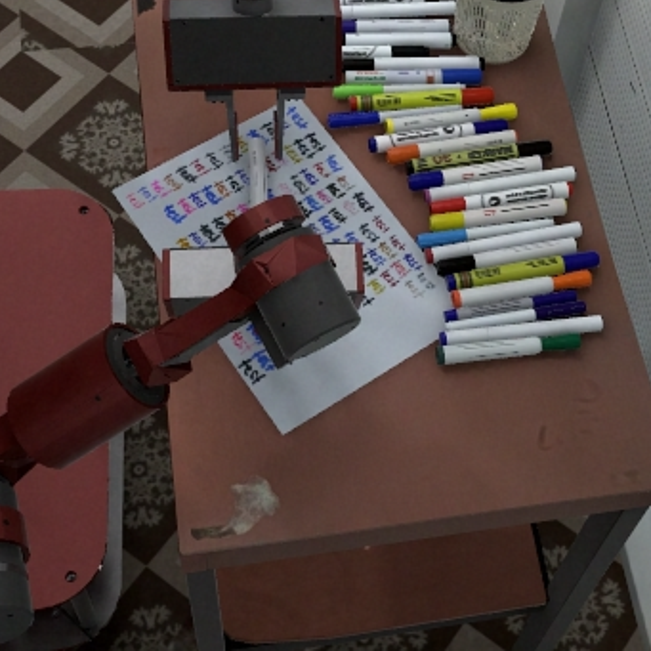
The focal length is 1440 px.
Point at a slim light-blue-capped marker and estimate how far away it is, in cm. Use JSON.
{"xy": [462, 237], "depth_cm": 137.9}
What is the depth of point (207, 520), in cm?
122.3
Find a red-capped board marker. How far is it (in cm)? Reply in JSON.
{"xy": [543, 193], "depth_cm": 140.8}
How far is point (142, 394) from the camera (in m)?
1.032
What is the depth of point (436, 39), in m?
1.493
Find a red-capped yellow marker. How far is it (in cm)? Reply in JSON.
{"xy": [369, 104], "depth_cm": 144.4}
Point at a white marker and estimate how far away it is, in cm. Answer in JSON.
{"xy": [501, 331], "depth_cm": 132.7}
